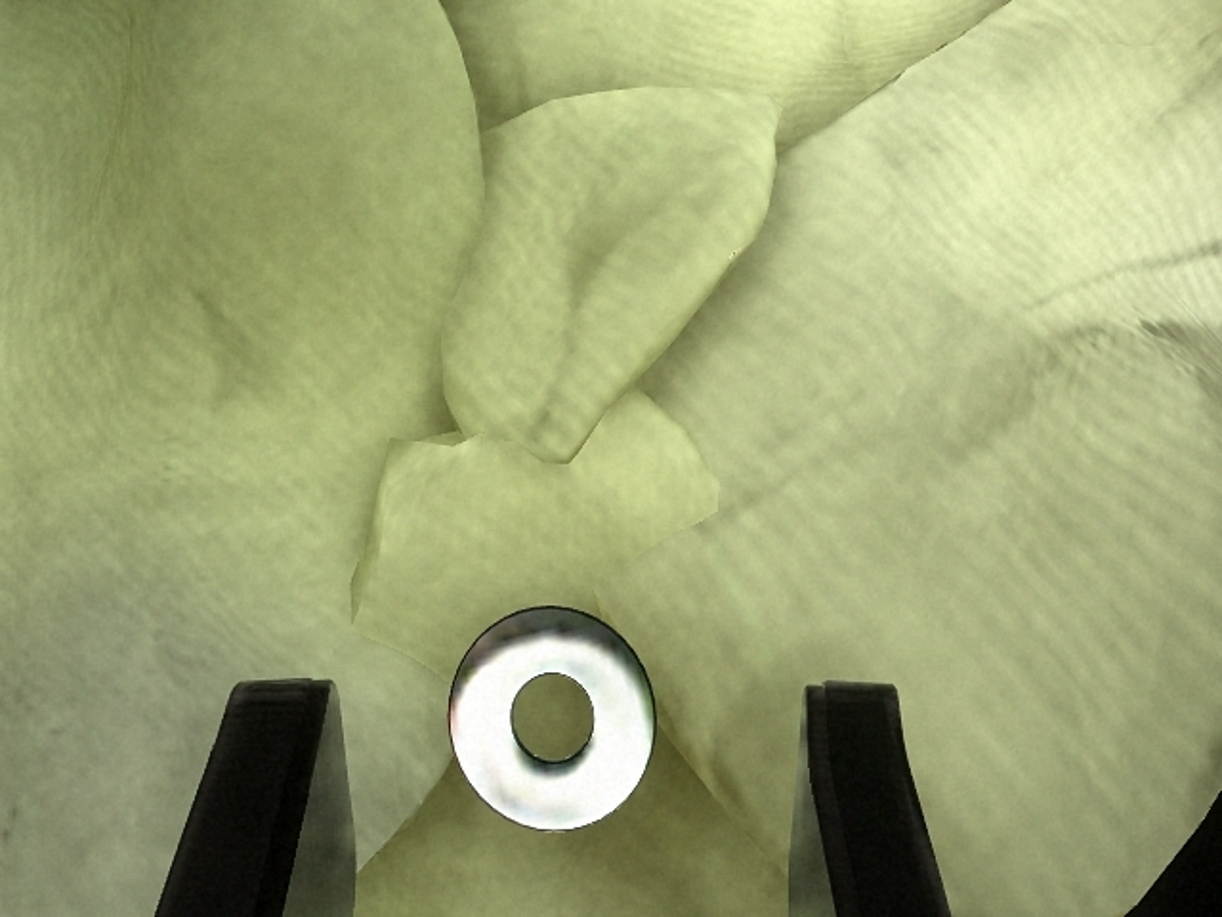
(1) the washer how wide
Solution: Around 2.0 cm, I'd say.
